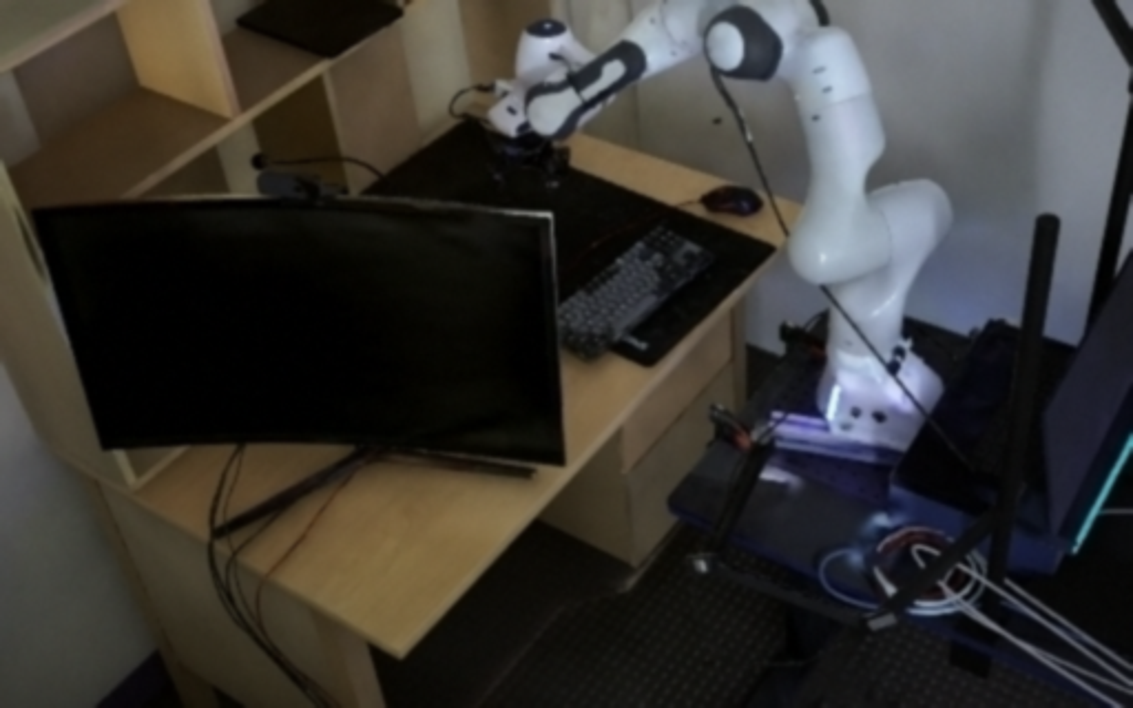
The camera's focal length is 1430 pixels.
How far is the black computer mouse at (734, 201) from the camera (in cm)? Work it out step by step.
Actual size ~ 12.3 cm
Endpoints: (699, 201), (763, 201)
Size in pixels = 763 - 699 = 64 px
Depth = focal length * actual size / size in pixels = 1430 * 12.3 / 64 = 274.8 cm
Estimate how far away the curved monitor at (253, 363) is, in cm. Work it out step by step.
Actual size ~ 72.4 cm
Endpoints: (80, 374), (559, 345)
Size in pixels = sqrt((559 - 80)**2 + (374 - 345)**2) = 480 px
Depth = focal length * actual size / size in pixels = 1430 * 72.4 / 480 = 215.7 cm
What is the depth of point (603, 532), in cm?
301.4
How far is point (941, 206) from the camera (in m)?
2.057
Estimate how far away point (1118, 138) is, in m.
2.640
